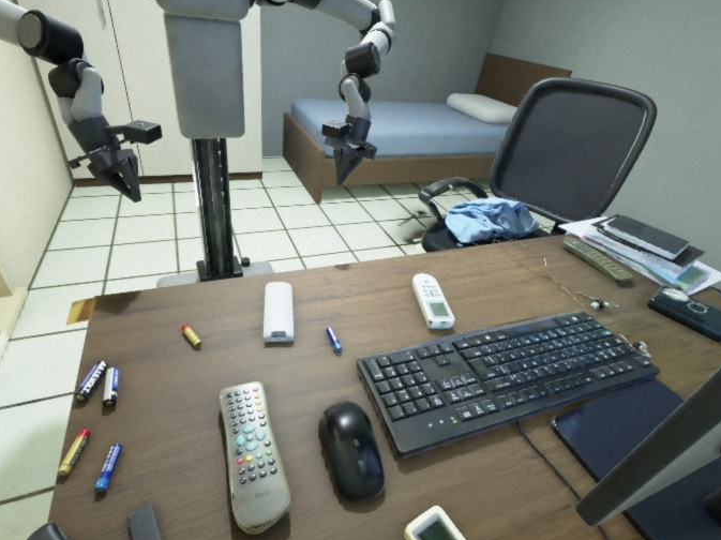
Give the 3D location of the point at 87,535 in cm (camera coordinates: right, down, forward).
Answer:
(-25.0, 24.2, 32.9)

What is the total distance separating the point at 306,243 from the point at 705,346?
1.741m

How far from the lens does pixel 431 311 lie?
62.4 cm

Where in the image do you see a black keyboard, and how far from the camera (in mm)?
[405,381], 499 mm

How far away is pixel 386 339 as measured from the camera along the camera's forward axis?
58.5cm

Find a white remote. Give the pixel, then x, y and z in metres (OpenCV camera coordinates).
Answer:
(423, 287), at (0.111, 0.031, 0.673)

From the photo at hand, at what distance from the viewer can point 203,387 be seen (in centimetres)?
46.7

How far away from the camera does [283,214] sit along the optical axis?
237.7 centimetres

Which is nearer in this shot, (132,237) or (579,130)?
(579,130)

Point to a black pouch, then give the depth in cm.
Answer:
(717, 330), 69.7 cm

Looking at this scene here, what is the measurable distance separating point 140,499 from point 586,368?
0.599 m

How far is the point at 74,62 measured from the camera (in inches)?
20.90

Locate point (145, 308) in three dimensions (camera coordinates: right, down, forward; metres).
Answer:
(-0.338, 0.059, 0.561)

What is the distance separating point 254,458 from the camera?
0.384 metres

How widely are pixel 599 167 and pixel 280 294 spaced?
140.2cm

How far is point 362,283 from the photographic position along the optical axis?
0.692m

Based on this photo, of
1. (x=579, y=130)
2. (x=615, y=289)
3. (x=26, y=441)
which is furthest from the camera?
(x=579, y=130)

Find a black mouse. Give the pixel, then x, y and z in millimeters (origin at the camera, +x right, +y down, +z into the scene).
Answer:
(344, 435), at (-19, 181, 407)

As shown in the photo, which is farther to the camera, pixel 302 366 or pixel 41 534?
pixel 302 366

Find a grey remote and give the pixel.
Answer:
(249,444)

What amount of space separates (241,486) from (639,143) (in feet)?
5.218

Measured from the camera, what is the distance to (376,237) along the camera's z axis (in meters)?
2.308
